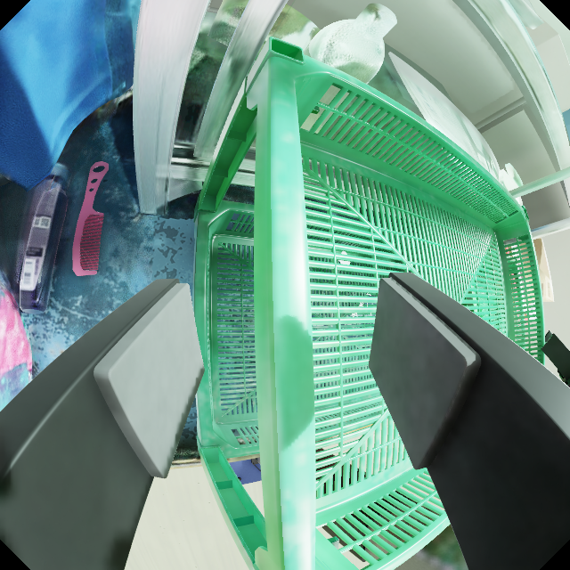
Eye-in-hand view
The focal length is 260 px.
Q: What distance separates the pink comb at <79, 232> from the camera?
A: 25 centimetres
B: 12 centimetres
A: A
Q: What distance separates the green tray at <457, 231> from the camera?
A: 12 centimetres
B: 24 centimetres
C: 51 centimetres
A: B
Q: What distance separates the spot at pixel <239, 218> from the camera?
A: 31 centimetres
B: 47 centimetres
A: A
